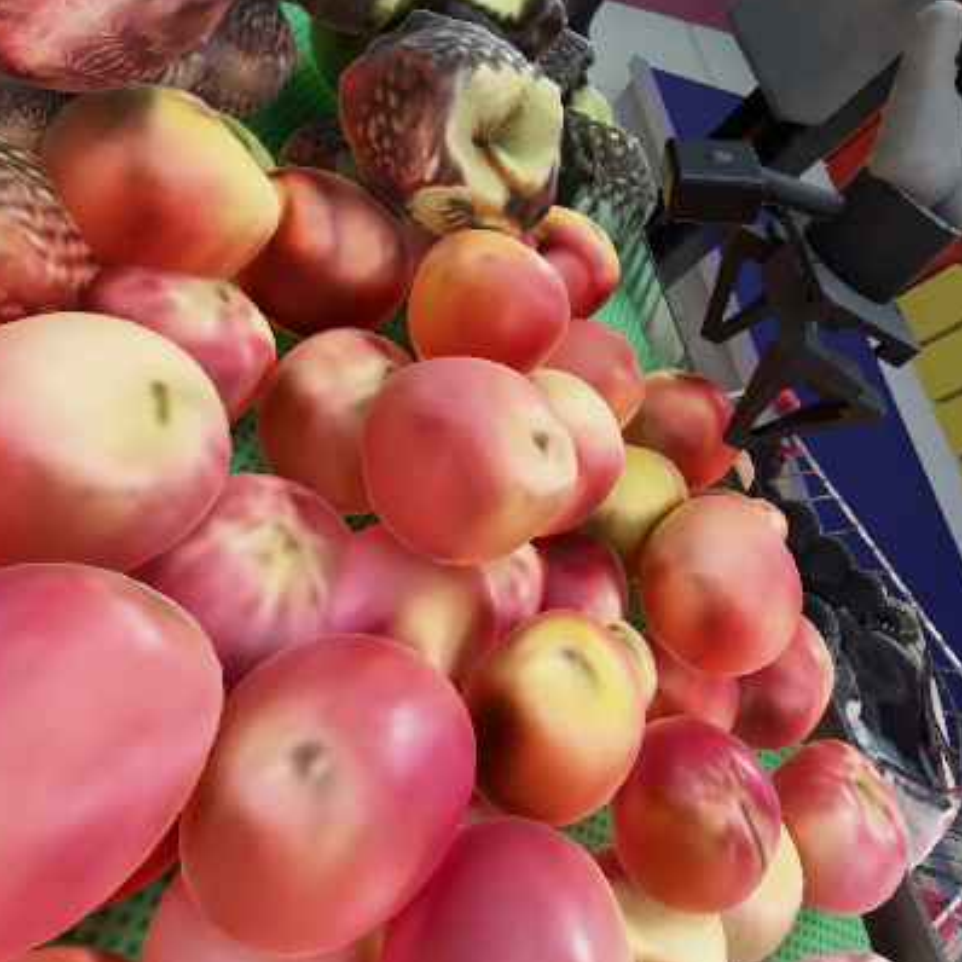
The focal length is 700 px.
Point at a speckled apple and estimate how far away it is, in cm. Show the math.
Position in the image: (501, 124)
Endpoints: (391, 206), (521, 54)
Size in pixels = √((521 - 391)² + (206 - 54)²) = 200 px
True size ≈ 8.4 cm
Depth = focal length × true size / size in pixels = 700 × 8.4 / 200 = 29.4 cm
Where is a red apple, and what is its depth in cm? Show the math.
Position in the image: (726, 552)
Endpoints: (657, 526), (783, 652)
Size in pixels = √((783 - 657)² + (652 - 526)²) = 178 px
True size ≈ 7.8 cm
Depth = focal length × true size / size in pixels = 700 × 7.8 / 178 = 30.7 cm
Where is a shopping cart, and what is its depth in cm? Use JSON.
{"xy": [946, 914], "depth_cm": 74.3}
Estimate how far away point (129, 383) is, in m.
0.19
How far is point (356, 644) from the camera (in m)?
0.20
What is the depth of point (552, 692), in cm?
22.3
